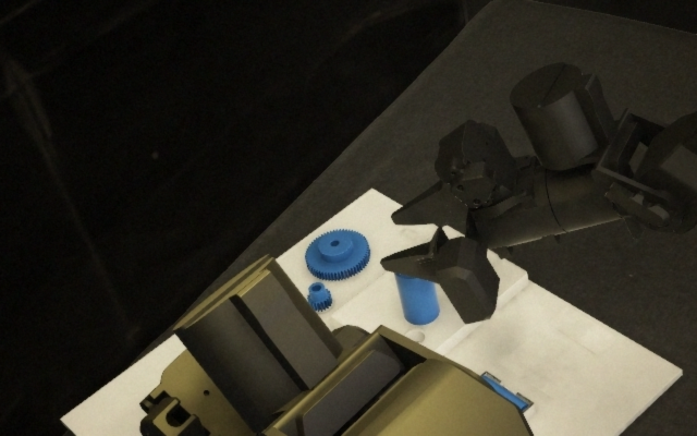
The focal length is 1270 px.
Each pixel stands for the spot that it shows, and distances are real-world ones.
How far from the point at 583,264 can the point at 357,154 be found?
0.964 feet

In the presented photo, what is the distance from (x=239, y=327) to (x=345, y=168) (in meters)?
0.782

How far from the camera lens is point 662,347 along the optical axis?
1.076 meters

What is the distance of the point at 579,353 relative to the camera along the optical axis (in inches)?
42.49

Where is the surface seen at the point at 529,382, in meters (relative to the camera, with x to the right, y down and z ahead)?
(0.152, 0.137, 1.067)

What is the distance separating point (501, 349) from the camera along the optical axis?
1.100 meters

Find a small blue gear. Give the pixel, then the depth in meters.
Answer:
[316, 294], 1.165 meters

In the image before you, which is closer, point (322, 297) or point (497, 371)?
point (497, 371)

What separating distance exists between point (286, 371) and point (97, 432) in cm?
60.2

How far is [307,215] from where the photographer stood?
4.230 feet

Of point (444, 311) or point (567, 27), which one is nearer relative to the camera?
point (444, 311)

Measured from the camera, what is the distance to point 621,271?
1.150 metres

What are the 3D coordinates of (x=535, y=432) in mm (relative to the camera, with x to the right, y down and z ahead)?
(151, 173, 1027)

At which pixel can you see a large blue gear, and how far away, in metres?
[330, 264], 1.205 metres

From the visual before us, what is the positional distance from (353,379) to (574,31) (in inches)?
37.94

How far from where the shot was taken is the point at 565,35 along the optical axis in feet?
4.710

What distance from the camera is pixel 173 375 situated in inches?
25.19

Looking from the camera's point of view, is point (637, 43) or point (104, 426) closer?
point (104, 426)

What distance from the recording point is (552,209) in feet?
3.261
